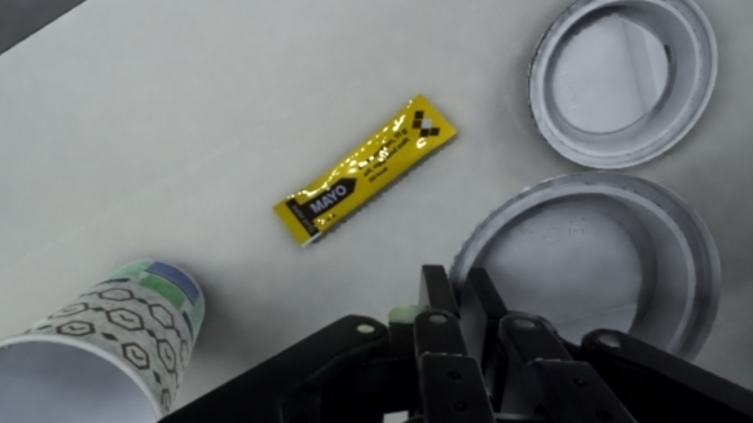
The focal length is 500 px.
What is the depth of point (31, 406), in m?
0.249
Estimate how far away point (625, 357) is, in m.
0.112
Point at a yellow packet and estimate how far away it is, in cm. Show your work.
Position in the image: (423, 122)
Edges: (288, 228), (438, 112)
Size in the image = sqrt((438 - 288)^2 + (228 - 112)^2) = 190 px
Physical size: about 11.0 cm
Distance = focal length * physical size / size in the image = 500 * 11.0 / 190 = 28.9 cm
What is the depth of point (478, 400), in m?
0.088
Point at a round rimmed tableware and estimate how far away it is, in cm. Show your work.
Position in the image: (584, 100)
Edges: (562, 14), (684, 135)
Size in the image = sqrt((684 - 562)^2 + (135 - 14)^2) = 172 px
Physical size: about 9.1 cm
Distance = focal length * physical size / size in the image = 500 * 9.1 / 172 = 26.5 cm
